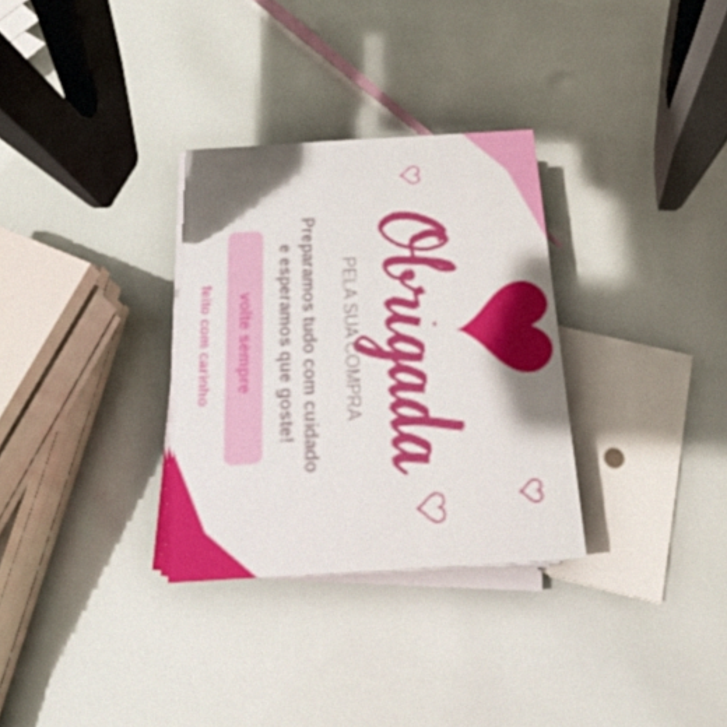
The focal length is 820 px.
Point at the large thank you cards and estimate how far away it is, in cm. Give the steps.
Pixel: (378, 455)
Edges: (368, 584), (378, 138)
Span in pixels = √((378 - 368)² + (584 - 138)²) = 446 px
Actual span ≈ 8.4 cm
Distance from the camera = focal length · actual span / span in pixels = 820 · 8.4 / 446 = 15.4 cm
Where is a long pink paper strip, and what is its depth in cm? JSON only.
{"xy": [288, 21], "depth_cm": 19.8}
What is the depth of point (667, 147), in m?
0.12
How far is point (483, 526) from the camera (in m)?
0.14
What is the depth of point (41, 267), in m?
0.14
